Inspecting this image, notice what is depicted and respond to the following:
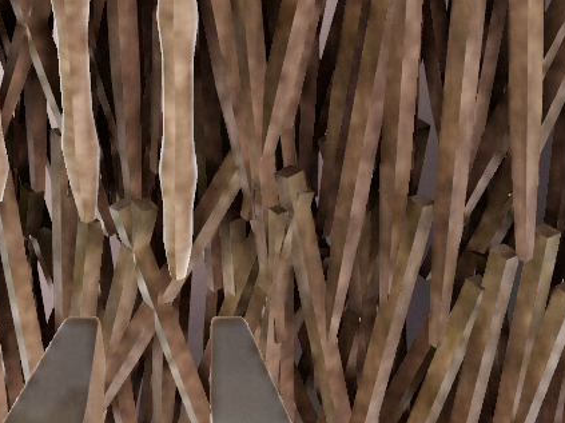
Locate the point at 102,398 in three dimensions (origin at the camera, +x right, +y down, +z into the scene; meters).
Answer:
(-0.022, 0.023, 0.124)

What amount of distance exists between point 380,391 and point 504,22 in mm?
74

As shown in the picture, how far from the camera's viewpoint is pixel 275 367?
197mm

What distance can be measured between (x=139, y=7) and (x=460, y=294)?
0.079 meters

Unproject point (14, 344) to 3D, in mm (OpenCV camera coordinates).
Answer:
(-57, 28, 214)

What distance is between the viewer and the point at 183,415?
216 millimetres

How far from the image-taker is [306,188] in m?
0.177

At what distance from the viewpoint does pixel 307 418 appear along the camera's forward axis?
0.219 metres

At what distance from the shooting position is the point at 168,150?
0.551 ft

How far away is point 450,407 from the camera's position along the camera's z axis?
7.99 inches

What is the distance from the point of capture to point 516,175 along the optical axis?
0.169 meters

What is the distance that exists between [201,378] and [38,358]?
0.033 m

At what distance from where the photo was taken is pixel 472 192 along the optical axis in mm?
178

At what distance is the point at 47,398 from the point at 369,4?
0.285ft

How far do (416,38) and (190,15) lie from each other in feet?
0.118

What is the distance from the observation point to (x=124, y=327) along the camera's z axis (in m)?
0.198

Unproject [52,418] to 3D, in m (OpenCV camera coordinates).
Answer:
(-0.024, 0.022, 0.107)

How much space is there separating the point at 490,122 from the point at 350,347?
54mm
